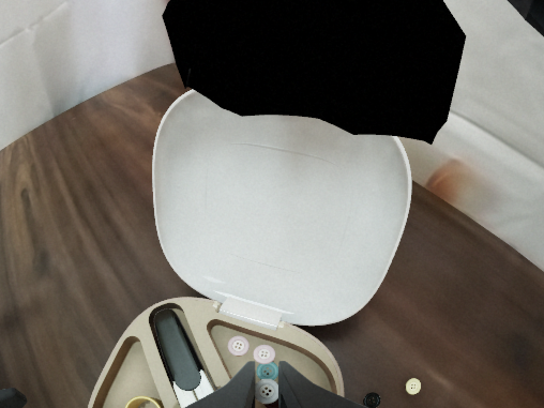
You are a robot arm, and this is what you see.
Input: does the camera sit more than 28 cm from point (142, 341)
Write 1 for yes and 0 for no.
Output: 0
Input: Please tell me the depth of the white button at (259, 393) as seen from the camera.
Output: 9.9 cm.
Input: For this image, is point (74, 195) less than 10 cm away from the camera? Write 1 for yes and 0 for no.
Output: 0
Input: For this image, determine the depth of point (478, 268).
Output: 19.9 cm.
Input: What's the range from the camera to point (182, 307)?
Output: 13.9 cm.
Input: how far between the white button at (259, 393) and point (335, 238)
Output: 7.9 cm.
